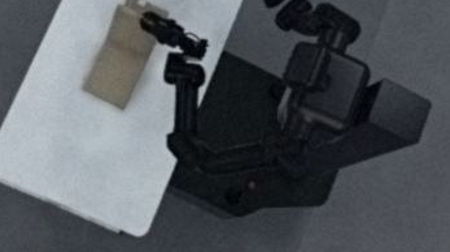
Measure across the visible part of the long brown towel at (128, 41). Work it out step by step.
Physical size ~ 39.3 cm
Edges: (102, 100), (146, 2)
Apparent size = sqrt((146 - 102)**2 + (100 - 2)**2) = 107 px
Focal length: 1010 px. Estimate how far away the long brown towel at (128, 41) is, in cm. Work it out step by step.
Depth = focal length * physical size / apparent size = 1010 * 39.3 / 107 = 371.0 cm
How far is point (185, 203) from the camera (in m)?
4.30
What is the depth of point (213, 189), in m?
4.02
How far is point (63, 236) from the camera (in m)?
4.15
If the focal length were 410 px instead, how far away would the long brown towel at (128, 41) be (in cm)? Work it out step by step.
Depth = focal length * physical size / apparent size = 410 * 39.3 / 107 = 150.6 cm
